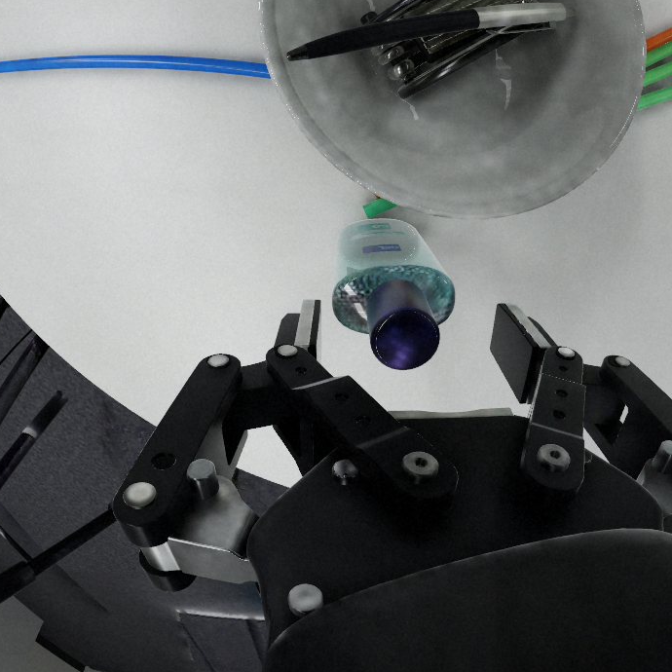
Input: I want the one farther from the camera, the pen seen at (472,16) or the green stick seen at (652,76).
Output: green stick
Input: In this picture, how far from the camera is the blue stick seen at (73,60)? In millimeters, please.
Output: 179
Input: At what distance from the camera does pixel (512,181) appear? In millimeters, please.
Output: 165
